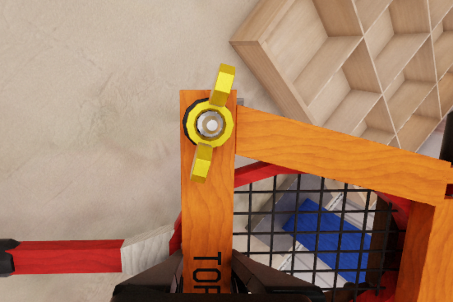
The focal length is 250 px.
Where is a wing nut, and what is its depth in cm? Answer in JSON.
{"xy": [220, 86], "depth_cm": 9.7}
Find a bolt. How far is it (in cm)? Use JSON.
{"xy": [214, 125], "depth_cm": 10.6}
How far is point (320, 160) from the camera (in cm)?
13.8
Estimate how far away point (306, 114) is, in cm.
30.5
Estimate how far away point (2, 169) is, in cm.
22.5
